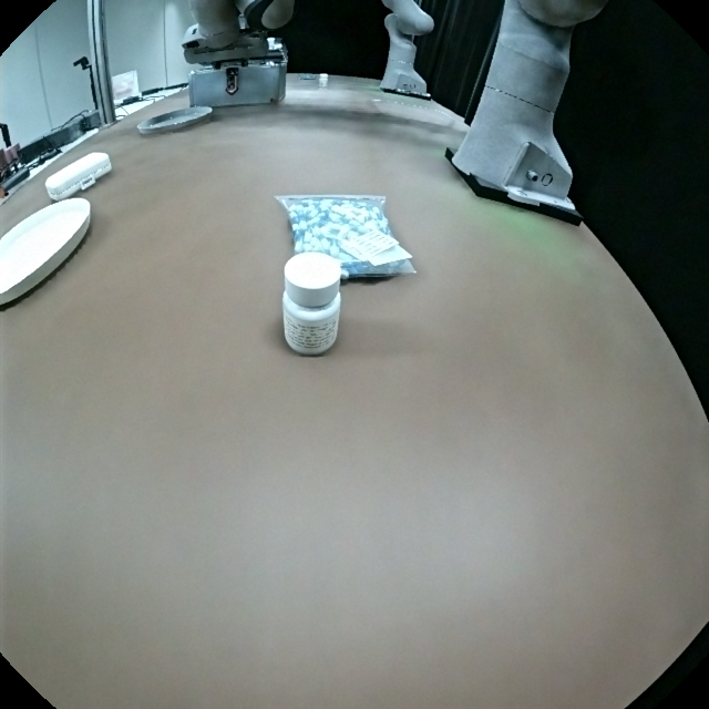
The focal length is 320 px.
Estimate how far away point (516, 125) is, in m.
0.314
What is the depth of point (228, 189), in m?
0.320
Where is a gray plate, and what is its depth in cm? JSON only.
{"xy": [168, 120], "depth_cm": 55.6}
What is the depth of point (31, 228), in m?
0.250
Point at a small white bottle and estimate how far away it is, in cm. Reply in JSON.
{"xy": [306, 332], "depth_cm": 17.8}
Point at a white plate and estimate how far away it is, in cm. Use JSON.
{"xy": [59, 238], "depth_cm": 24.4}
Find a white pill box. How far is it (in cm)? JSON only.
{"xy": [83, 167], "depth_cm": 30.3}
